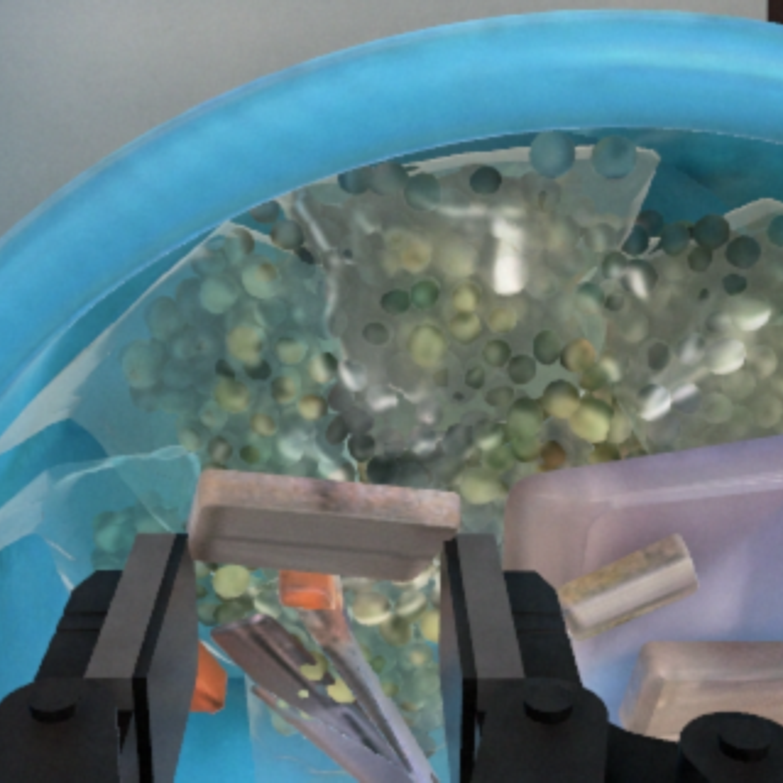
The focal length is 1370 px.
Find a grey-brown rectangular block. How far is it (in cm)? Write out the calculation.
Pixel: (258, 517)
Opposite edges: (191, 513), (450, 539)
Size in the image = √((450 - 191)² + (539 - 513)²) = 260 px
Physical size ≈ 3.3 cm
Distance from the camera = focal length · physical size / size in the image = 1370 · 3.3 / 260 = 17.4 cm
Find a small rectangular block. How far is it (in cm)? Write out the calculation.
Pixel: (593, 610)
Opposite edges: (615, 560), (638, 616)
Size in the image = √((638 - 615)² + (616 - 560)²) = 61 px
Physical size ≈ 1.2 cm
Distance from the camera = focal length · physical size / size in the image = 1370 · 1.2 / 61 = 27.0 cm
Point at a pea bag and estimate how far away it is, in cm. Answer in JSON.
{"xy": [245, 390], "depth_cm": 25.4}
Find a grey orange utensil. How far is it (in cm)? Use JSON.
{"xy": [387, 747], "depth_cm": 29.3}
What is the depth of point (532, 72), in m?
0.18
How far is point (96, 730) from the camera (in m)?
0.13
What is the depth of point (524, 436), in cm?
25.0
